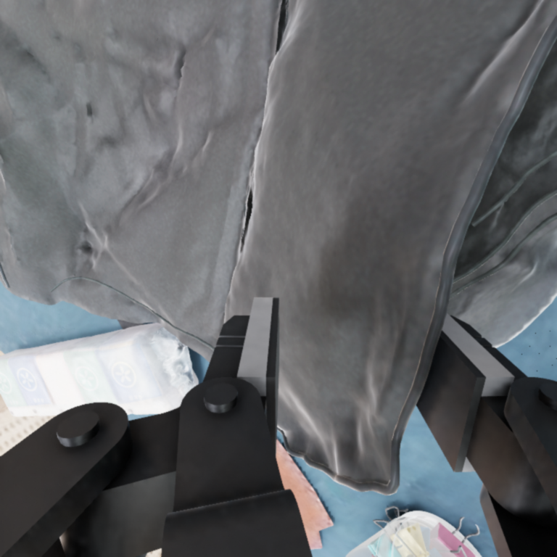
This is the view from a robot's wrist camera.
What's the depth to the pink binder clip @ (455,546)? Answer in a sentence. From where the picture was taken, the pink binder clip @ (455,546) is about 256 millimeters away.
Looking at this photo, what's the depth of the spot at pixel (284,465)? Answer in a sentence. Relative to the camera, the spot at pixel (284,465) sits at a depth of 318 millimeters.
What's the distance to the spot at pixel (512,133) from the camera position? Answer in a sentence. The z-distance from the camera to the spot at pixel (512,133) is 159 millimeters.
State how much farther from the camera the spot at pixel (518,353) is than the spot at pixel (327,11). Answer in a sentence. The spot at pixel (518,353) is farther from the camera than the spot at pixel (327,11) by 87 millimeters.
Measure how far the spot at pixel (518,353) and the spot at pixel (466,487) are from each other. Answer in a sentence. A straight line from the spot at pixel (518,353) to the spot at pixel (466,487) would be 114 millimeters long.
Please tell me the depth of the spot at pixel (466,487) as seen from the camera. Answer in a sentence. The photo places the spot at pixel (466,487) at a depth of 254 millimeters.
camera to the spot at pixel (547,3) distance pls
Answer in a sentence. The distance from the camera to the spot at pixel (547,3) is 62 millimeters.
